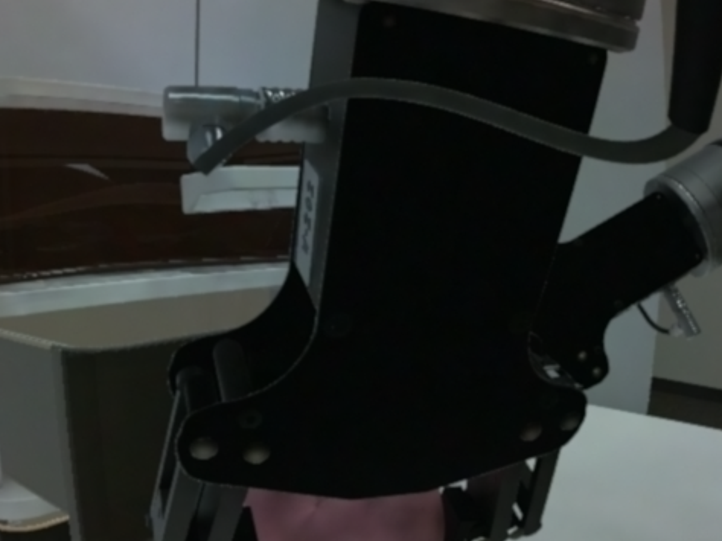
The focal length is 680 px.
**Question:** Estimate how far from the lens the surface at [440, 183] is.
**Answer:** 10.8 centimeters.

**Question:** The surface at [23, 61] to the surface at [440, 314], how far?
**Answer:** 58.9 centimeters.

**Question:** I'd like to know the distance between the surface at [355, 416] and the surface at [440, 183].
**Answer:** 4.8 centimeters.

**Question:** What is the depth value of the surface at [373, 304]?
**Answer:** 11.6 centimeters.

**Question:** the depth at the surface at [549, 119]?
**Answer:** 10.8 centimeters.

